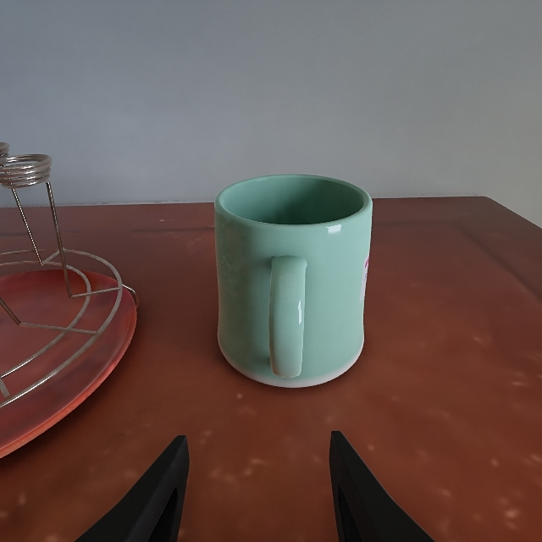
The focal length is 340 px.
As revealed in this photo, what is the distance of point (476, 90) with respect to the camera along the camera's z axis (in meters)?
0.396

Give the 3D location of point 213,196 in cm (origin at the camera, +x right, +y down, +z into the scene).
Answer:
(-7.7, -10.0, 45.6)

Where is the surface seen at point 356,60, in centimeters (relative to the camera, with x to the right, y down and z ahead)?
(9.5, -23.5, 37.8)

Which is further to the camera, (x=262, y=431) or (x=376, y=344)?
(x=376, y=344)

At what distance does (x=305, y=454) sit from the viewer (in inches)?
6.38

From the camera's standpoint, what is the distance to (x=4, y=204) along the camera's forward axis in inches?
17.97

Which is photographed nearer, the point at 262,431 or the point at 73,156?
the point at 262,431

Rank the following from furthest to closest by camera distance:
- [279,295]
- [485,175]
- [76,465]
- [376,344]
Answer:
[485,175] → [376,344] → [76,465] → [279,295]

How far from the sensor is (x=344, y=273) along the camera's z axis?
16.6cm

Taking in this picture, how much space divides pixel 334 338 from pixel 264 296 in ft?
0.155

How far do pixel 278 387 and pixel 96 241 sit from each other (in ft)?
0.885

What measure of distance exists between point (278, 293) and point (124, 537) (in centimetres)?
8.9

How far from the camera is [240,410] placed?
18.3cm

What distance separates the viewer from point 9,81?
1.256 ft

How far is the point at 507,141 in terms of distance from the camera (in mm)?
426

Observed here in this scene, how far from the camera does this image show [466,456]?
16.0 centimetres

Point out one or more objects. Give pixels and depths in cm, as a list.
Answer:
- green mug [318, 256]: 15.5 cm
- wire mug rack [58, 354]: 21.7 cm

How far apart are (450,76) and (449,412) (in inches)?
14.95
